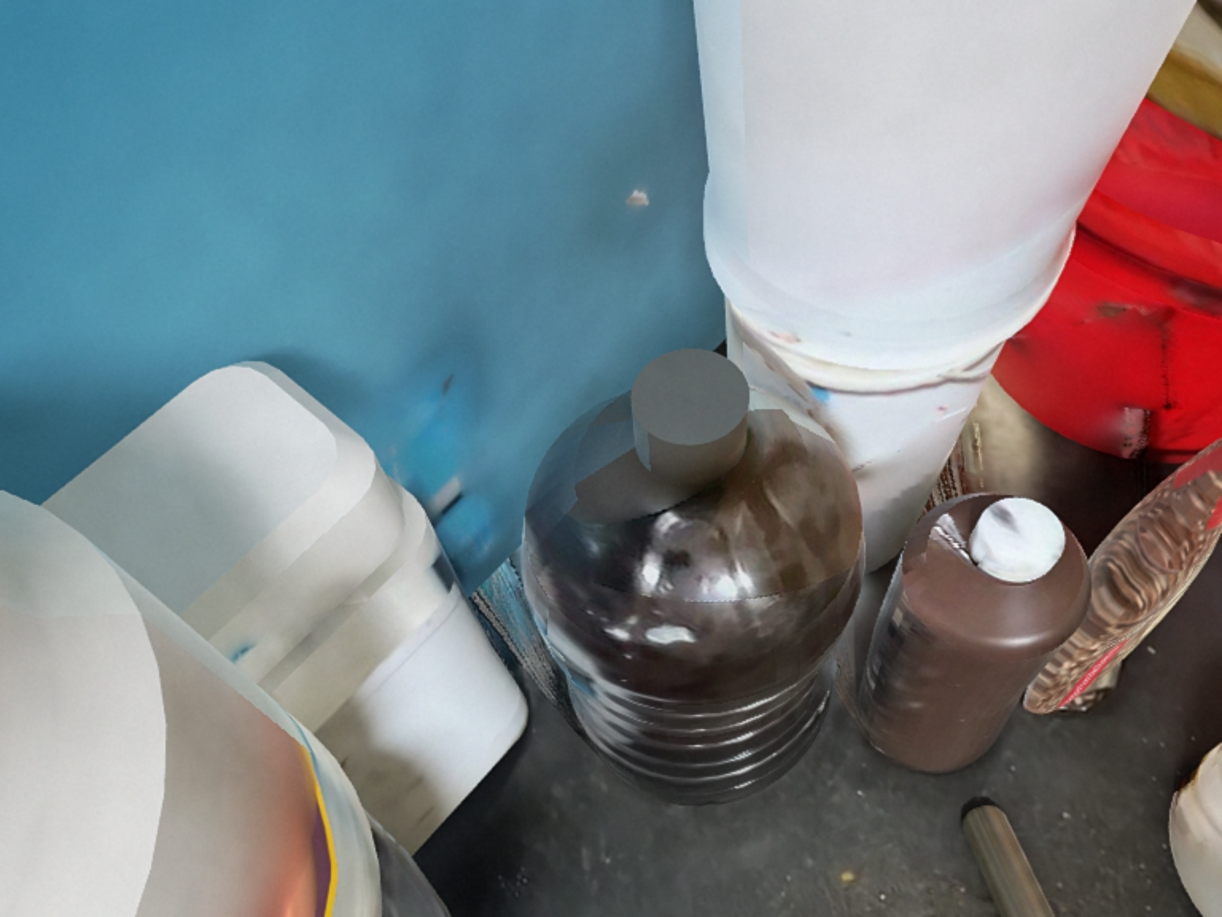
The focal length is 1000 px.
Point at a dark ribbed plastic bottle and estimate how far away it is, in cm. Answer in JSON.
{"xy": [672, 634], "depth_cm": 36.6}
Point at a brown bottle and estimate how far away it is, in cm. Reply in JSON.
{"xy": [947, 653], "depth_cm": 41.3}
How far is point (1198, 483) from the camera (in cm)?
41.3
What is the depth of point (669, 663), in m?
0.372
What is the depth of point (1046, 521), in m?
0.390
